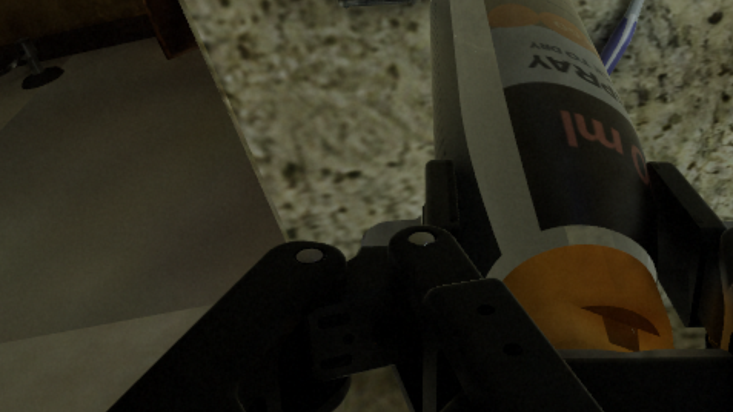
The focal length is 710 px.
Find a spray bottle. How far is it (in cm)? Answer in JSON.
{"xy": [583, 146], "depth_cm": 15.4}
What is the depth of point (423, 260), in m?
0.12
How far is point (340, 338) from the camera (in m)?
0.12
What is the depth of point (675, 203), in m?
0.15
